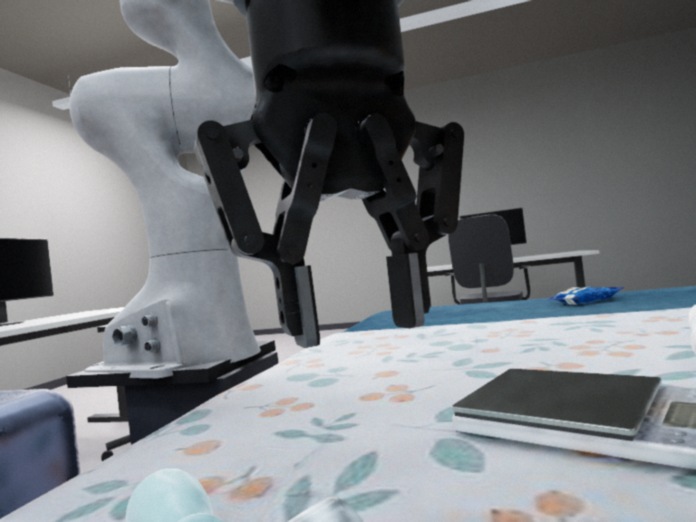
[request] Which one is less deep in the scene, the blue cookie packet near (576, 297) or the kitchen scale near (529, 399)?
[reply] kitchen scale
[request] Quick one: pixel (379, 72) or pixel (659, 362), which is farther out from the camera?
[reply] pixel (659, 362)
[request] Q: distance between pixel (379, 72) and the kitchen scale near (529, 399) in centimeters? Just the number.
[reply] 20.6
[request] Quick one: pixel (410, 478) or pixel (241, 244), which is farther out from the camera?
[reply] pixel (410, 478)
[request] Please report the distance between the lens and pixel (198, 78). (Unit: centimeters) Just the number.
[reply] 56.6
